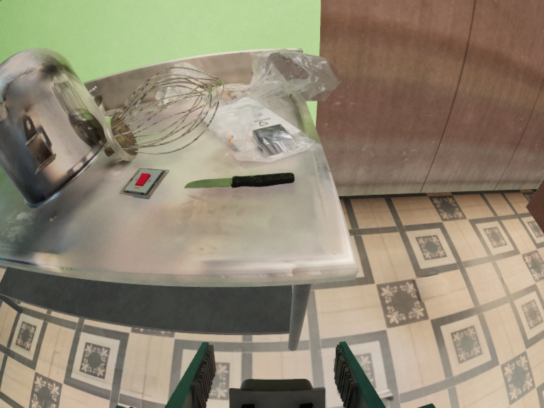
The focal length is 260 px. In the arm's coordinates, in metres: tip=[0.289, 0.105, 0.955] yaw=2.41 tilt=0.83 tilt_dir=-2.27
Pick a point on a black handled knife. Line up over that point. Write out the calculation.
Black handled knife: at (283, 180)
Spot straight below the gripper: (280, 399)
Error right in the picture ≈ 0.017 m
Error up in the picture ≈ 0.337 m
Picture right, in the arm's axes = (cos(yaw), sin(yaw)) = (cos(2.41), sin(2.41)) = (-0.744, 0.668)
Picture up, in the arm's axes = (-sin(yaw), cos(yaw)) = (-0.668, -0.744)
Move = error right × picture right + error up × picture up = 0.017 × (-0.744, 0.668) + 0.337 × (-0.668, -0.744) = (-0.238, -0.239) m
Target = tip + move = (0.289, 0.105) + (-0.238, -0.239) = (0.051, -0.134) m
Length of the move = √((-0.238)² + (-0.239)²) = 0.337 m
Lined up to begin with (within 0.02 m)? 0.337 ≥ 0.02, so no
